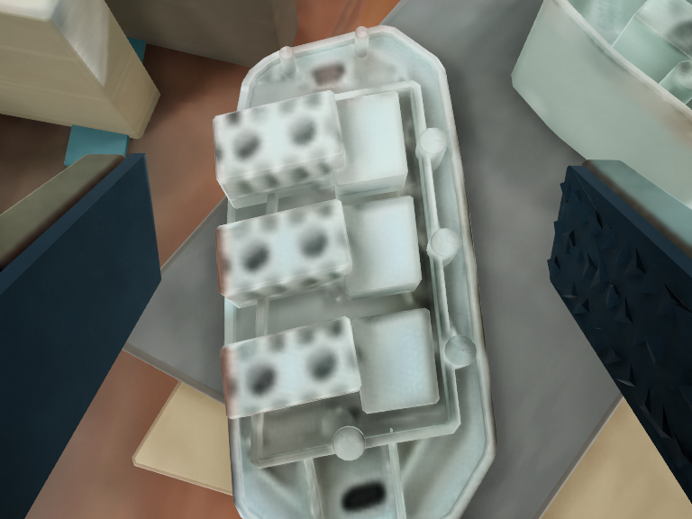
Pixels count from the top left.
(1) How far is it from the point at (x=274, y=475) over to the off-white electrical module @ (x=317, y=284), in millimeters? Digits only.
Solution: 37
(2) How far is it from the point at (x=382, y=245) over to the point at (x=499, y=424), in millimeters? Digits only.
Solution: 48
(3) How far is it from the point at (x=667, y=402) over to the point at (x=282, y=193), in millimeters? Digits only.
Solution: 80
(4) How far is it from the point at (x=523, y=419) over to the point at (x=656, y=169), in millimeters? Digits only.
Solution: 57
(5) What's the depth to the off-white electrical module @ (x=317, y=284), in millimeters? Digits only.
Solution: 117
